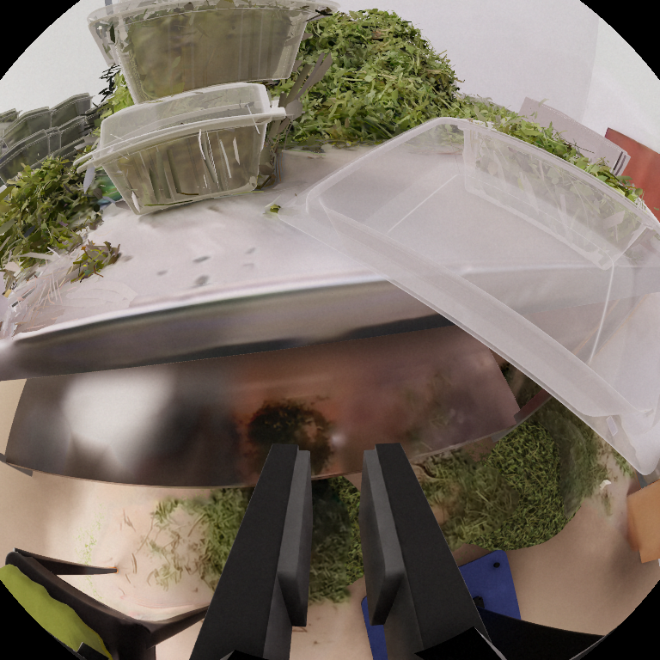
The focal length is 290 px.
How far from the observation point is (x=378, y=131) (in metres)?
0.233

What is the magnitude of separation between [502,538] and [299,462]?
0.909 m

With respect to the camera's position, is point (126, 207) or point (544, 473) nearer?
point (126, 207)

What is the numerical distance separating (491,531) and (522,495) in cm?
14.2

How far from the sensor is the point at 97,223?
130 millimetres

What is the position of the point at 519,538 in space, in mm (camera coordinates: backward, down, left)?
(-549, 616, -560)

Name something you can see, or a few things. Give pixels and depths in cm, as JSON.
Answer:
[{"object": "closed container", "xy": [233, 124], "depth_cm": 9.5}, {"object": "clear plastic container", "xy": [542, 271], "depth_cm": 7.6}, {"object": "loose greens", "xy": [508, 489], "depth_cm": 64.1}]

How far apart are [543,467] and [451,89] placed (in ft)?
3.271

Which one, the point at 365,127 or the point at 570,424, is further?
the point at 570,424

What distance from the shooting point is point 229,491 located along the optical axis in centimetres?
68.3

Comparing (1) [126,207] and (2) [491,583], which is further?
(2) [491,583]

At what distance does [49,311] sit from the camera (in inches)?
3.11

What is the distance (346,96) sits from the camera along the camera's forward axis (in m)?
0.201

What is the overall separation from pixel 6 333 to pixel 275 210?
0.482 feet

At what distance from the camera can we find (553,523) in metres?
0.551

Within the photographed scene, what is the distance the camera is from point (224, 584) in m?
0.027

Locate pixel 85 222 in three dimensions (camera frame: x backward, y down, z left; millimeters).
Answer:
(-131, -72, 163)

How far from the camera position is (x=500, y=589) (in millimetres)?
442
